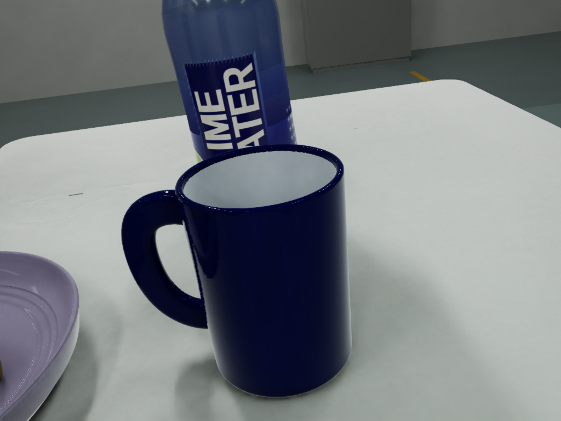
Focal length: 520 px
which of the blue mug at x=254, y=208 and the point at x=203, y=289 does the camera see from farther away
the point at x=203, y=289

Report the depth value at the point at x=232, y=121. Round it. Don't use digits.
thirty-three centimetres

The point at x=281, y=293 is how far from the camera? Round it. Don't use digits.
twenty centimetres

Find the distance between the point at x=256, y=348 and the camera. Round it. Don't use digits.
twenty-two centimetres

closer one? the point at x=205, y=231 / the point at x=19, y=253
the point at x=205, y=231

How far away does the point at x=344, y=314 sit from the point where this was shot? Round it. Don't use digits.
twenty-three centimetres

